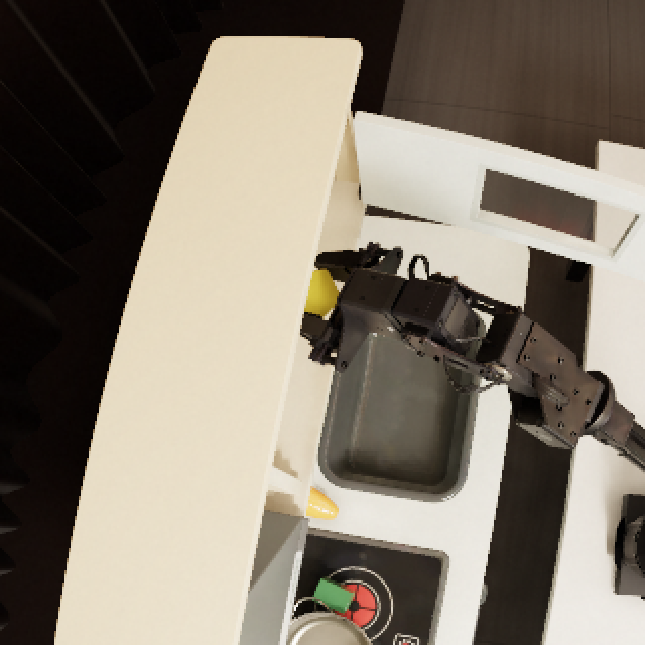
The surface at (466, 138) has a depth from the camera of 46.2 centimeters.
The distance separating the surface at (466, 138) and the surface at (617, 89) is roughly 132.8 centimeters.
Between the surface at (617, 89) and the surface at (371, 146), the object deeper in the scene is the surface at (617, 89).
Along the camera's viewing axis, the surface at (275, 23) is 174.7 centimeters out.
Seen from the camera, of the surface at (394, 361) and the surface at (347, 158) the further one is the surface at (394, 361).
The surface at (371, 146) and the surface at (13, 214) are 113.9 centimeters apart.
